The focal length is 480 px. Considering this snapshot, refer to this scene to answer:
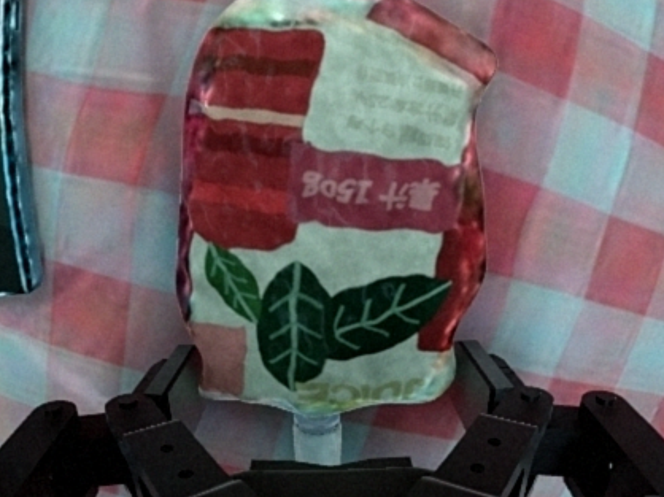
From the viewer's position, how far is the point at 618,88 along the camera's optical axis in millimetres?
135

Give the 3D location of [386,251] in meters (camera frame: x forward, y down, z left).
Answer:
(0.119, 0.001, -0.014)

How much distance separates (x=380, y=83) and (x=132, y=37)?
82 millimetres

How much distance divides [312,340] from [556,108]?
0.105 metres

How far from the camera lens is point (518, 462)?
7.0 cm

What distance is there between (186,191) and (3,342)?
0.103 meters

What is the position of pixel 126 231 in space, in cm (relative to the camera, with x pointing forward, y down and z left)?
(14.2, -0.6, 6.6)

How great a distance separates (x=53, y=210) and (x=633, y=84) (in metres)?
0.202

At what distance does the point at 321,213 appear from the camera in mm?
116

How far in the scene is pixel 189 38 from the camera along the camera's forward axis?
0.131m

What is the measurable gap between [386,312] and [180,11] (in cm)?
10.9

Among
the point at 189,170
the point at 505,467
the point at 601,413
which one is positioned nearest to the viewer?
the point at 505,467

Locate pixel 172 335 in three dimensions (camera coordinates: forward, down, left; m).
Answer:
(0.149, 0.028, 0.053)

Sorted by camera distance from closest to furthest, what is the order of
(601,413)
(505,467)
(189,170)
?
(505,467) < (601,413) < (189,170)

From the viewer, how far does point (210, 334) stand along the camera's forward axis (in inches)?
5.04

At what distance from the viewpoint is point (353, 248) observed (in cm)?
11.8

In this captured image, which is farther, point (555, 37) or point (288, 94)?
point (555, 37)

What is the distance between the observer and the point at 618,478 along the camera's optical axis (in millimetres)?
76

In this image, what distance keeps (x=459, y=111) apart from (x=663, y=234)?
98 mm

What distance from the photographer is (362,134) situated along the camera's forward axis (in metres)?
0.112

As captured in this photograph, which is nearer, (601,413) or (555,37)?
(601,413)

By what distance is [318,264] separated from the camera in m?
0.120
